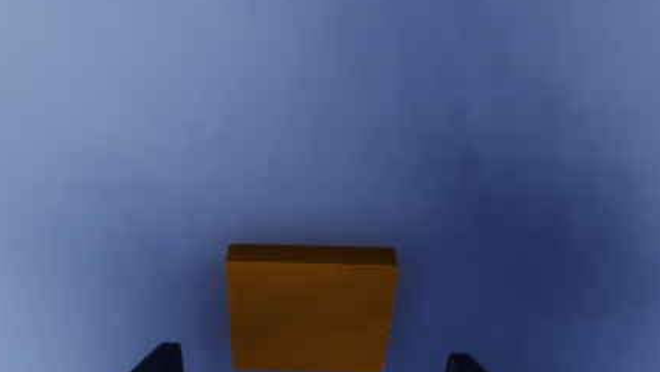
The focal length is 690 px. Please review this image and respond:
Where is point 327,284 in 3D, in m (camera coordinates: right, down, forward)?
(0.000, 0.015, 0.105)

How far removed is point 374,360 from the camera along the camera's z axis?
4.56 inches

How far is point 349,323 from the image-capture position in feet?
0.361

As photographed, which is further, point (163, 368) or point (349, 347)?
point (349, 347)

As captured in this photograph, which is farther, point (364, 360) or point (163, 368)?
point (364, 360)

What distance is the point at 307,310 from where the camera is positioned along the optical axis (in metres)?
0.108

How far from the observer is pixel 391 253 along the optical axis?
0.344 feet

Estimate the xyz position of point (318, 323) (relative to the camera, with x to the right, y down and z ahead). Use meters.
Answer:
(-0.002, 0.022, 0.110)

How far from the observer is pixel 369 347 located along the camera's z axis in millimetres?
114

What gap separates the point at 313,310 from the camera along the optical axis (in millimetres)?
108

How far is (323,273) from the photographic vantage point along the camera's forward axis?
0.103 meters

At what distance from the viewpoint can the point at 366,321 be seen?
0.110m

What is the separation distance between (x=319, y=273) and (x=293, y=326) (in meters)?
0.013

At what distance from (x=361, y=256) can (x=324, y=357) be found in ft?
0.072

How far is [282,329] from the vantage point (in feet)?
0.363

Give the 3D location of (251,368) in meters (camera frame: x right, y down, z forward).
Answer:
(-0.013, 0.031, 0.117)
